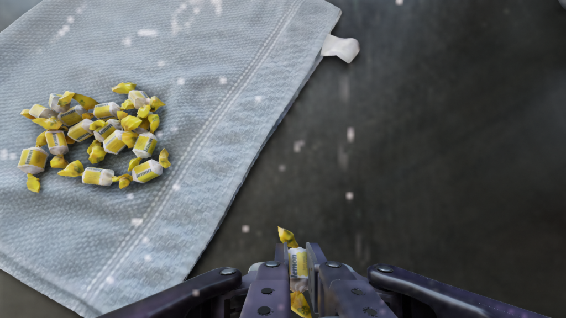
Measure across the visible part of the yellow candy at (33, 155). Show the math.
Real size ≈ 4.8 cm
Edges: (26, 184), (39, 134)
Size in pixels = √((39 - 26)² + (184 - 134)²) = 52 px
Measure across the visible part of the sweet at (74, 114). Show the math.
Real size ≈ 3.6 cm
Edges: (66, 125), (88, 97)
Size in pixels = √((88 - 66)² + (125 - 97)²) = 36 px
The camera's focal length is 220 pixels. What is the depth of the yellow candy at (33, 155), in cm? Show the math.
Distance = focal length × real size / size in pixels = 220 × 4.8 / 52 = 20.3 cm
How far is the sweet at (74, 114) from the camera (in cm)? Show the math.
Distance = focal length × real size / size in pixels = 220 × 3.6 / 36 = 22.0 cm
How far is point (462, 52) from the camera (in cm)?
27.7
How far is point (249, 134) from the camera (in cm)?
22.3
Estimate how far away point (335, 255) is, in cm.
19.5
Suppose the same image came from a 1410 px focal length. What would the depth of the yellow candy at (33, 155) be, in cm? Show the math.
Distance = focal length × real size / size in pixels = 1410 × 4.8 / 52 = 130.2 cm
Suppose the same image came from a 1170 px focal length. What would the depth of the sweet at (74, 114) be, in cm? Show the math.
Distance = focal length × real size / size in pixels = 1170 × 3.6 / 36 = 117.0 cm
